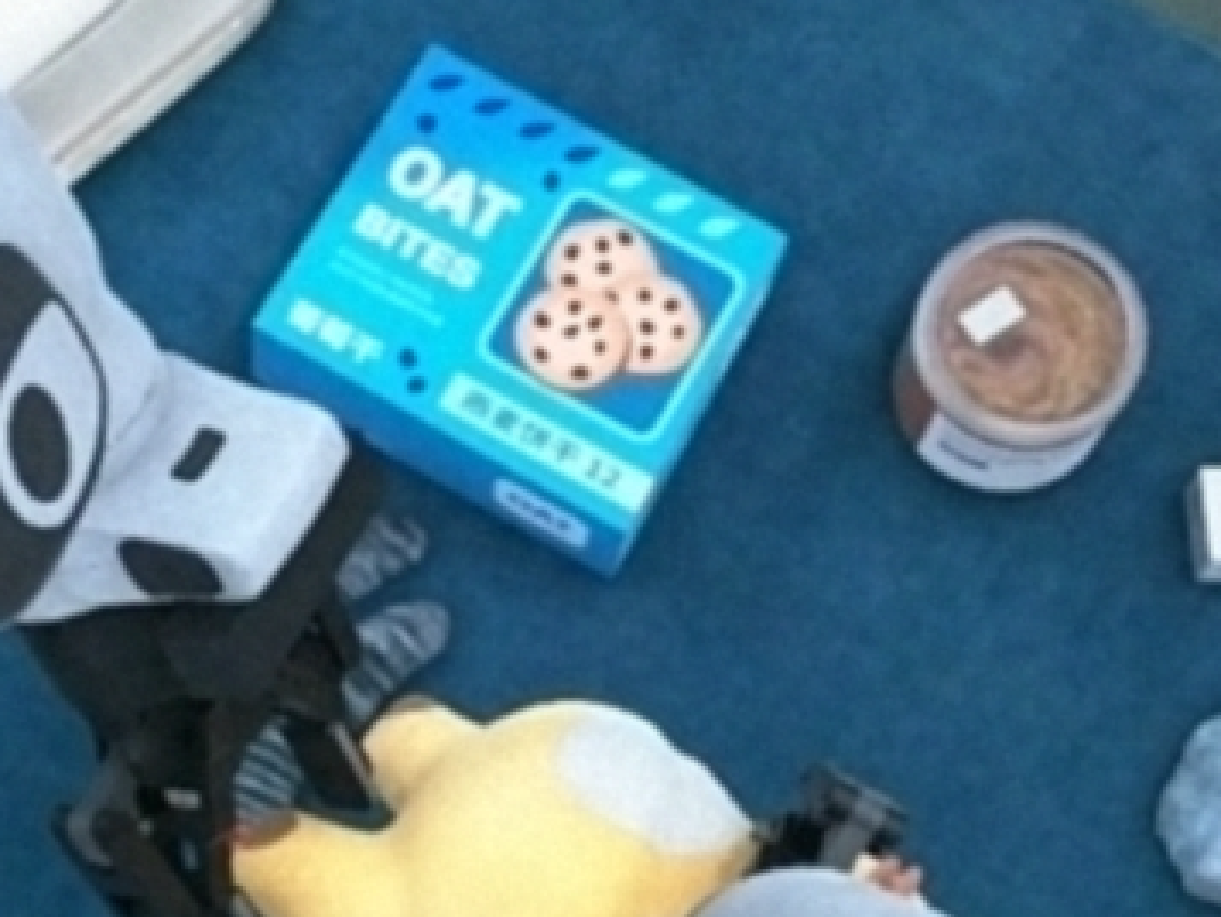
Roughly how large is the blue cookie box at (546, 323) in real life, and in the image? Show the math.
Actual span ≈ 16.4 cm
Edges: (328, 204), (704, 410)
Apparent span = √((704 - 328)² + (410 - 204)²) = 429 px
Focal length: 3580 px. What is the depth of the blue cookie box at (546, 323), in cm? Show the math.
Depth = focal length × actual span / apparent span = 3580 × 16.4 / 429 = 136.9 cm
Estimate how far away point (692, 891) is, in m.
1.148
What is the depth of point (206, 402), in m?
1.060
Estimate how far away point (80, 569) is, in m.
1.049
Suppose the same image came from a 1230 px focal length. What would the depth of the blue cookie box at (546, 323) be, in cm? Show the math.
Depth = focal length × actual span / apparent span = 1230 × 16.4 / 429 = 47.0 cm
